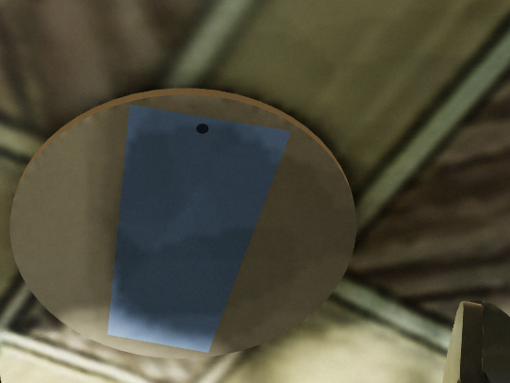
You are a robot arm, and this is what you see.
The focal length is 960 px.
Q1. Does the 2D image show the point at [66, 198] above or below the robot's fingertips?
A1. Above.

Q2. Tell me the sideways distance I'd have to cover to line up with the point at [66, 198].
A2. Left by 0.02 metres.

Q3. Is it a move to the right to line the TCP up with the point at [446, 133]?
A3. Yep.

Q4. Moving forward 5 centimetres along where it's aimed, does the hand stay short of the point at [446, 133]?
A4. Nope.

